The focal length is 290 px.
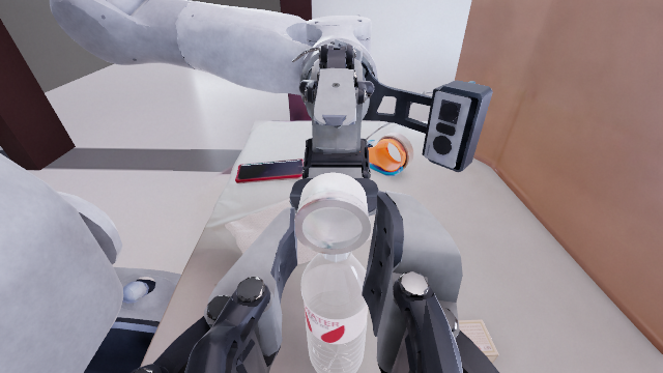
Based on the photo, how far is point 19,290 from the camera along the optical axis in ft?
0.706

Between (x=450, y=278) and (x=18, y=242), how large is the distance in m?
0.300

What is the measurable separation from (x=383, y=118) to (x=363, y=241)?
195 mm

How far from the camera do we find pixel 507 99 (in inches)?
26.67

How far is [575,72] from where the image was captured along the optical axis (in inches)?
19.90

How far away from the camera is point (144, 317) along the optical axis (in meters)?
0.544

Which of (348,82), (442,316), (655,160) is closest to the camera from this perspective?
(442,316)

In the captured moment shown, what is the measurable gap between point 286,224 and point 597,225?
58.0 cm

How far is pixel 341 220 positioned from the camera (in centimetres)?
14.7

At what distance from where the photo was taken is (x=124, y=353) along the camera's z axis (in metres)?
0.560

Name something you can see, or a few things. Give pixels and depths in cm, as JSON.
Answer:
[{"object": "phone", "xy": [270, 173], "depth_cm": 72.0}, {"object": "orange tape dispenser", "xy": [405, 148], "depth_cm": 68.2}]

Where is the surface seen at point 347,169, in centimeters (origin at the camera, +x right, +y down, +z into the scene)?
(1.2, -1.2, 21.1)

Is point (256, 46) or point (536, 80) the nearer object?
point (256, 46)

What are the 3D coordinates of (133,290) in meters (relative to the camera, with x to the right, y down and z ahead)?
(-0.376, 0.197, 0.552)

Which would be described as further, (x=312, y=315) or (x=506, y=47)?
(x=506, y=47)

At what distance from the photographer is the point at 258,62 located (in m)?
0.331

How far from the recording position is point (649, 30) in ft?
1.285

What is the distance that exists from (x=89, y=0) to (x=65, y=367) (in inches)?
15.09
